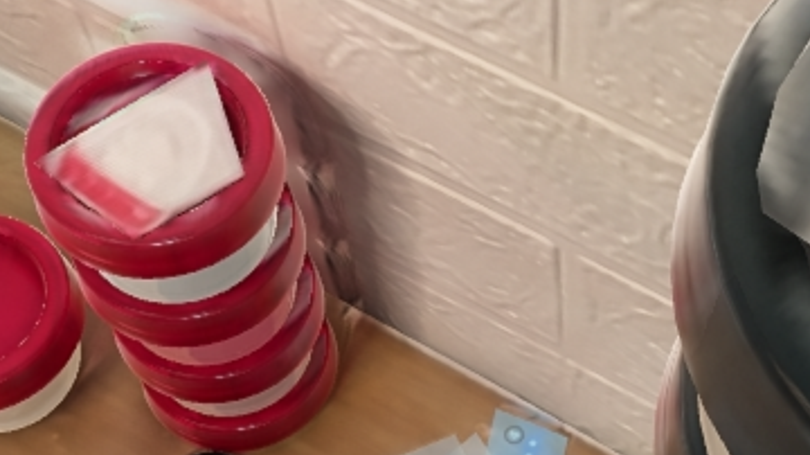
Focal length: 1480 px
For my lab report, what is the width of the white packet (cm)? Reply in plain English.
Measured across, the white packet comes to 5.0 centimeters.

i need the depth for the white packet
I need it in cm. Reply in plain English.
The photo places the white packet at a depth of 44.7 centimeters.

